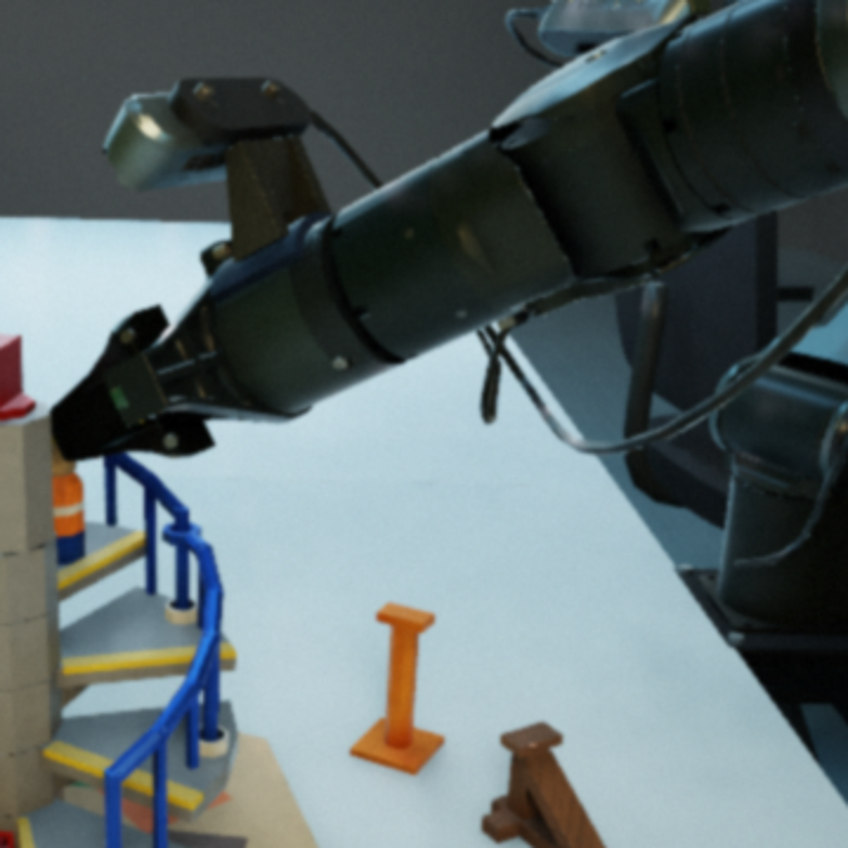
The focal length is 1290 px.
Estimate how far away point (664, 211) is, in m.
0.374
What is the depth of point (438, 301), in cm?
41.2
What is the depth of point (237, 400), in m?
0.453
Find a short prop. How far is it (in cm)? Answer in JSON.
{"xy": [530, 811], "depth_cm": 58.0}
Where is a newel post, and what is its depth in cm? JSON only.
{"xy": [20, 483], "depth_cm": 47.4}
